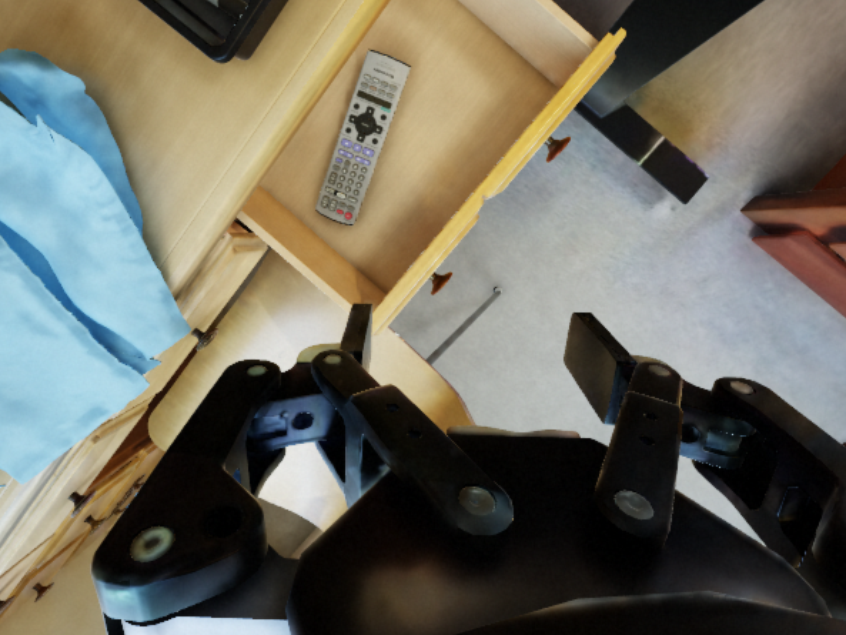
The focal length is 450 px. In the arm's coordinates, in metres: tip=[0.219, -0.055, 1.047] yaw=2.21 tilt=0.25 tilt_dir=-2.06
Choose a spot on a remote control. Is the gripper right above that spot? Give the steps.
Remote control: pixel (335, 193)
Where the gripper would land: (452, 236)
Offset right in the picture: about -0.145 m
Offset up in the picture: about 0.065 m
Picture right, in the arm's axes = (cos(yaw), sin(yaw)) = (cos(2.21), sin(2.21)) = (-0.597, 0.803)
Picture up, in the arm's axes = (-sin(yaw), cos(yaw)) = (-0.803, -0.597)
Move = offset right * picture right + offset up * picture up = -0.145 * (-0.597, 0.803) + 0.065 * (-0.803, -0.597) = (0.034, -0.155) m
Target = tip + move = (0.219, -0.055) + (0.034, -0.155) = (0.253, -0.210) m
Length of the move = sqrt(0.034^2 + (-0.155)^2) = 0.159 m
Lined up (within 0.02 m)? 0.159 >= 0.02, so no
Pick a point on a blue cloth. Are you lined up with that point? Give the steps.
Blue cloth: pixel (54, 278)
Where the gripper would land: (452, 236)
Offset right in the picture: about -0.349 m
Offset up in the picture: about -0.026 m
Picture right, in the arm's axes = (cos(yaw), sin(yaw)) = (cos(2.21), sin(2.21)) = (-0.597, 0.803)
Picture up, in the arm's axes = (-sin(yaw), cos(yaw)) = (-0.803, -0.597)
Move = offset right * picture right + offset up * picture up = -0.349 * (-0.597, 0.803) + (-0.026) * (-0.803, -0.597) = (0.229, -0.265) m
Target = tip + move = (0.219, -0.055) + (0.229, -0.265) = (0.448, -0.320) m
Length of the move = sqrt(0.229^2 + (-0.265)^2) = 0.350 m
Lined up (within 0.02 m)? 0.350 >= 0.02, so no
